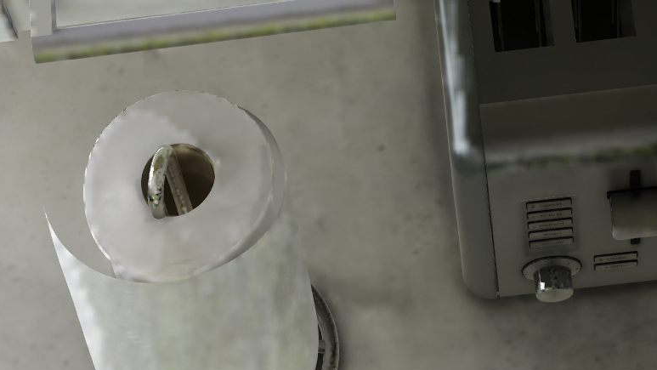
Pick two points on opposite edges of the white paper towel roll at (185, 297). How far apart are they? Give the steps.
True span: about 13.6 cm
Endpoints: (83, 332), (304, 259)
Span in the image = sqrt((304 - 83)^2 + (332 - 259)^2) = 233 px
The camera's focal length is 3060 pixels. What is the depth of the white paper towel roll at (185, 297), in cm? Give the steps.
Distance = focal length * true span / span in the image = 3060 * 13.6 / 233 = 178.6 cm
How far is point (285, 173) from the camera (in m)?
1.672
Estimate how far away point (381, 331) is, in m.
1.935
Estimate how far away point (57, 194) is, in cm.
199.4
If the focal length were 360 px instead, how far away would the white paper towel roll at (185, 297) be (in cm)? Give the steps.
Distance = focal length * true span / span in the image = 360 * 13.6 / 233 = 21.0 cm
